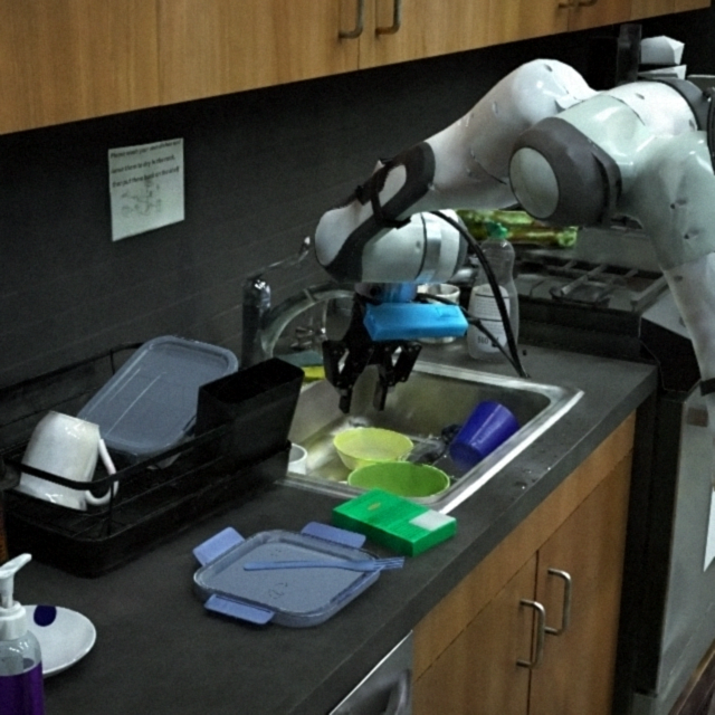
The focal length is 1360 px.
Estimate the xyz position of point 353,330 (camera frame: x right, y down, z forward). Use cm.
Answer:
(-0.5, -3.6, 177.5)

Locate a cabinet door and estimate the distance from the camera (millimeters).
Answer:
(493, 657), 1837 millimeters

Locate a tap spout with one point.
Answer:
[317, 291]

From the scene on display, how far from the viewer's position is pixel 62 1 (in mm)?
1298

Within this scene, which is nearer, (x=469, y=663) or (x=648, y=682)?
(x=469, y=663)

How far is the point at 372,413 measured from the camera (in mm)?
2289

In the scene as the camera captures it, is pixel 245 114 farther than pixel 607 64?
No

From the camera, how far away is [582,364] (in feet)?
7.455

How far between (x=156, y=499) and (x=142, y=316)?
40.4cm

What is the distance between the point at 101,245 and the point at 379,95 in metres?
0.854

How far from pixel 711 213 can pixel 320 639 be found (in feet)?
1.892

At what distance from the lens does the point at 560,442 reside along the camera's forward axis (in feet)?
6.328

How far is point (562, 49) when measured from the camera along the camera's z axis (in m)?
3.419

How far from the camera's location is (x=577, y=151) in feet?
4.030

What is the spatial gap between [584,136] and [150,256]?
3.021 ft

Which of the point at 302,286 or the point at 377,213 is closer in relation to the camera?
the point at 377,213

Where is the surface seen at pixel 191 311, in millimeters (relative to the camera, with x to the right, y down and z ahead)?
(-258, -72, 2119)

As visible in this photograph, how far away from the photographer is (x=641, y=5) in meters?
2.951

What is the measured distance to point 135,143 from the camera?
75.85 inches
